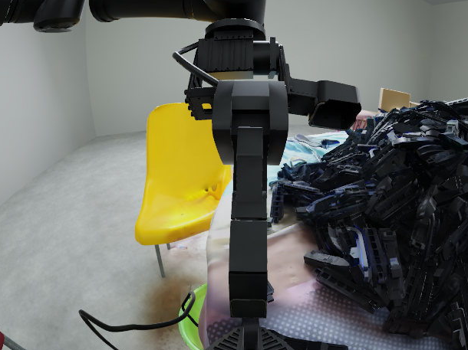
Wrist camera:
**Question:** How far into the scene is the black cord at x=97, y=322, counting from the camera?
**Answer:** 149 mm.

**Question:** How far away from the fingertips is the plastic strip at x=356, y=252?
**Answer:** 133 mm.

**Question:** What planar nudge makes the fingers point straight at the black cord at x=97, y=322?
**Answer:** Left by 138 mm, down by 16 mm.

